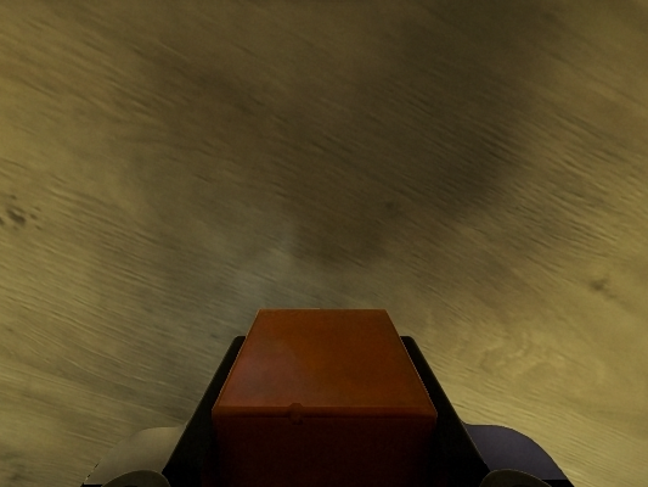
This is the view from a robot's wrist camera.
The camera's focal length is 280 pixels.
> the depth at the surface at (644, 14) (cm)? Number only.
12.6
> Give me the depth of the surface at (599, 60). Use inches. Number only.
5.1
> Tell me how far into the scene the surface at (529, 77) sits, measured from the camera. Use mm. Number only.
130
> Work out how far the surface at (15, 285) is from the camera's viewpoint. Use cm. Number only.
14.1
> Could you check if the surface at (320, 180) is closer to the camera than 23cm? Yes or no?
yes
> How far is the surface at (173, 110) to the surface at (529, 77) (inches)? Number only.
6.4
